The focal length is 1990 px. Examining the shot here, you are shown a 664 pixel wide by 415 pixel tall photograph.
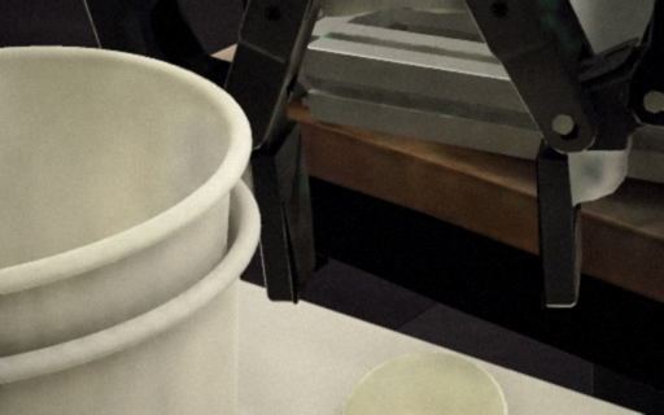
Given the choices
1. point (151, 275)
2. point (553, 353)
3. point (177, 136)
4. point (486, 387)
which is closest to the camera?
point (151, 275)

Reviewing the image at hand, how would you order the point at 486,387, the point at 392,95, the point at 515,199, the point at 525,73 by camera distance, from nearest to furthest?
the point at 525,73
the point at 486,387
the point at 515,199
the point at 392,95

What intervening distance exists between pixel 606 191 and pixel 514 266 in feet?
1.598

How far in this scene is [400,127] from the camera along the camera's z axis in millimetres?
931

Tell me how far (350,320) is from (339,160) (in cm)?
45.2

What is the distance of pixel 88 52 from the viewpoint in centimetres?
33.1

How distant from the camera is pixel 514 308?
0.913 metres

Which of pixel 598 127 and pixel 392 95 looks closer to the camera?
pixel 598 127

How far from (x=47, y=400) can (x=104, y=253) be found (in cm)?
2.3

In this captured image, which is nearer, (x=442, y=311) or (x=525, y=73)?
(x=525, y=73)

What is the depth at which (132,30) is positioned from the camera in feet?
1.370

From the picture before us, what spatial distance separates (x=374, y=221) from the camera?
965mm

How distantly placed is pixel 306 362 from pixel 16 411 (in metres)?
0.227

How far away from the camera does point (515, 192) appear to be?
0.878 m

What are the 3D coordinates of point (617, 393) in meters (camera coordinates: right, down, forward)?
(0.139, 0.090, 0.963)

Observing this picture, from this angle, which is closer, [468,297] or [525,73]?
[525,73]

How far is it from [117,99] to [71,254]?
7.3cm

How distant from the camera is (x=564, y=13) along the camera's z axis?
418mm

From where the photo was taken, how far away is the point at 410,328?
2.319 meters

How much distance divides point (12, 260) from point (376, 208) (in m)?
0.619

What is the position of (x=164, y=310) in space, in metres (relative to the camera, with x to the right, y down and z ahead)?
(-0.023, 0.014, 0.273)

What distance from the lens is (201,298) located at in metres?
0.278

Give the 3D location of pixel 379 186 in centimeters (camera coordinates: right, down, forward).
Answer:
(2.3, -1.0, 94.7)
